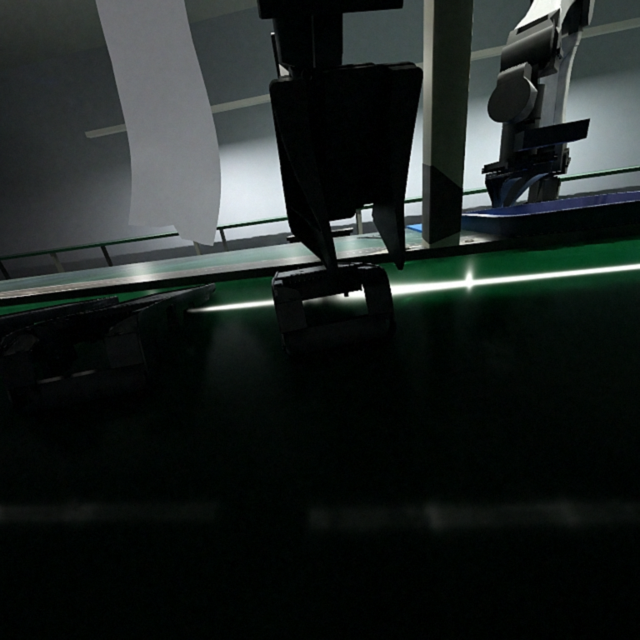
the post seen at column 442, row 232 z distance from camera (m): 0.360
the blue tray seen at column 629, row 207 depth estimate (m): 0.332
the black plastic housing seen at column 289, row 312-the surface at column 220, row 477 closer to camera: surface at column 220, row 477
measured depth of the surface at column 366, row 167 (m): 0.235
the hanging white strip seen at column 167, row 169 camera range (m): 0.348
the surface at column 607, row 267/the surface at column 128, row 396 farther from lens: surface at column 607, row 267
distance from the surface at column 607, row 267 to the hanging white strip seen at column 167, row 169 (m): 0.497
